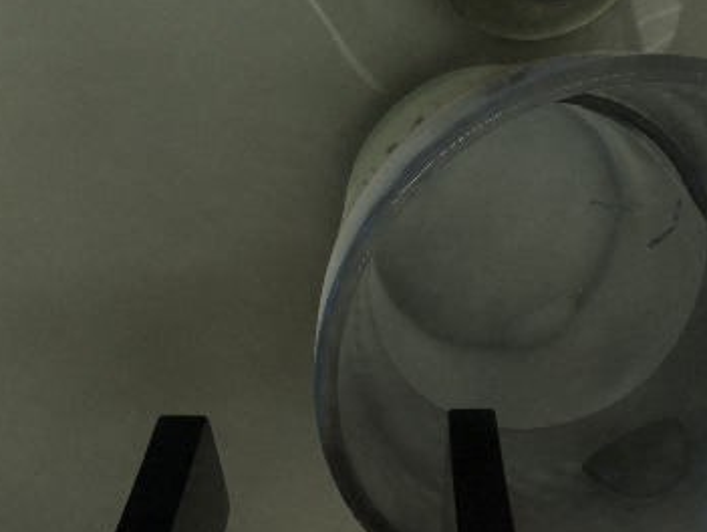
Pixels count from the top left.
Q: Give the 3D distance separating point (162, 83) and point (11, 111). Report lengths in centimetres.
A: Approx. 3.5 centimeters
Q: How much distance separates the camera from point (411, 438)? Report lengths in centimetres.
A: Approx. 15.2 centimeters
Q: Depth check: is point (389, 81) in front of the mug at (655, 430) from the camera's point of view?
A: No
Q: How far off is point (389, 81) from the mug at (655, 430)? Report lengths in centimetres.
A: Approx. 10.7 centimeters
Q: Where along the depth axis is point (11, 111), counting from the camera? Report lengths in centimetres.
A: Approx. 19.3 centimeters
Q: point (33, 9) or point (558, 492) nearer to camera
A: Point (558, 492)
